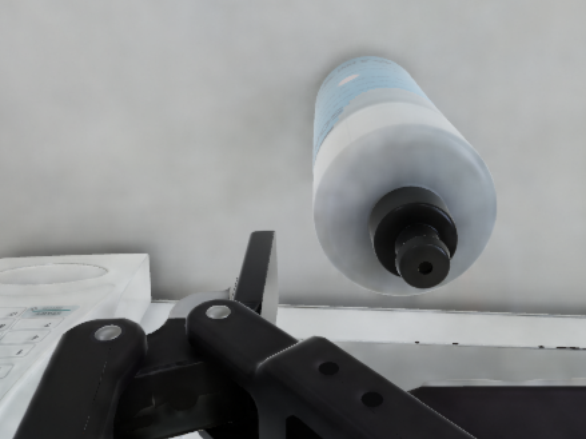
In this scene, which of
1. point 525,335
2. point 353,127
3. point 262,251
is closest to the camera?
point 262,251

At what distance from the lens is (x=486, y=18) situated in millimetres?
336

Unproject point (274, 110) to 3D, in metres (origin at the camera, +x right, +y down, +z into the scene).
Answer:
(-0.011, -0.066, 0.362)

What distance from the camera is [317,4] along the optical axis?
1.109 ft

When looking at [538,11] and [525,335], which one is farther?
[525,335]

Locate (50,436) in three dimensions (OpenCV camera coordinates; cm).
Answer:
(-3.2, 2.9, 8.3)

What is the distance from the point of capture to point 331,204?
7.68 inches

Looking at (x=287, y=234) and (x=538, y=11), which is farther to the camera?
(x=287, y=234)

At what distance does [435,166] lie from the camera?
18.8 centimetres

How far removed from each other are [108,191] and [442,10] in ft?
0.76

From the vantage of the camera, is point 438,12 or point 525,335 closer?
point 438,12

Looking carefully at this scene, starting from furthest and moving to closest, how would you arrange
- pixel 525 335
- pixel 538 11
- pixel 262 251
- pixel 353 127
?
pixel 525 335 → pixel 538 11 → pixel 353 127 → pixel 262 251

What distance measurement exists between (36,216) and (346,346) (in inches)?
8.41

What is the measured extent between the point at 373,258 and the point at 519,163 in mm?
209

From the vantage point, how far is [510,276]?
398mm

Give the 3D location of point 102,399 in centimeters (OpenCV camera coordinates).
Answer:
(-2.8, 2.6, 9.1)

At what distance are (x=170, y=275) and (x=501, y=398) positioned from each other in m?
0.34

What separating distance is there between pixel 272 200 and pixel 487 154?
13.9 cm

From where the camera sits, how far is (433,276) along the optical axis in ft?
0.54

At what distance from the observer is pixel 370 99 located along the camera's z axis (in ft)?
0.76

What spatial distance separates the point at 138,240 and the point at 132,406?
11.89 inches

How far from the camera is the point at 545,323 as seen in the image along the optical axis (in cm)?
37.7

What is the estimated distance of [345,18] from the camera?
0.34 meters
